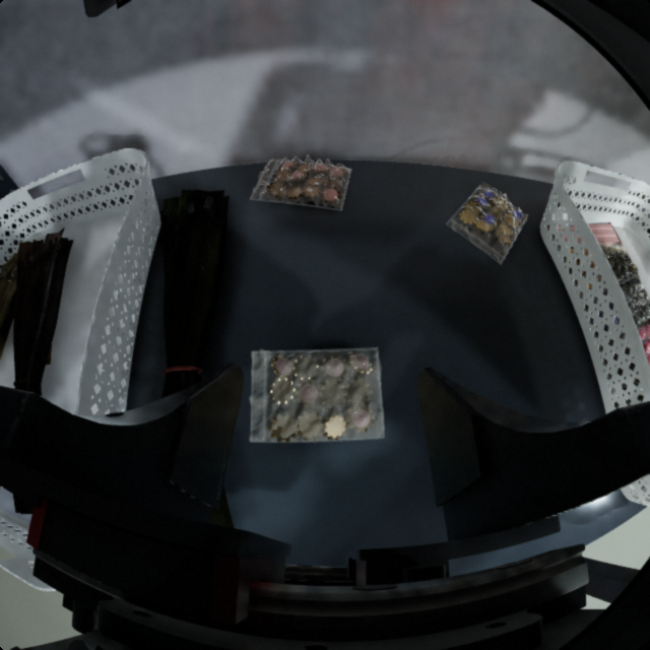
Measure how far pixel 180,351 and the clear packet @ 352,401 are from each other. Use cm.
11.2cm

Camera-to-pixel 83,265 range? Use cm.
23.2cm

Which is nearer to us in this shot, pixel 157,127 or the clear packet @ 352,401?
the clear packet @ 352,401

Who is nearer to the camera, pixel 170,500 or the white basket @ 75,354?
pixel 170,500

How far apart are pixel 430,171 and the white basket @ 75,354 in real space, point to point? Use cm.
36.5cm

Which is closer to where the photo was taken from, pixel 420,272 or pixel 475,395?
pixel 475,395

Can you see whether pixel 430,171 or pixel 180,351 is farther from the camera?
pixel 430,171

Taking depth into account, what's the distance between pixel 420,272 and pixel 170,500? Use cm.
21.6cm

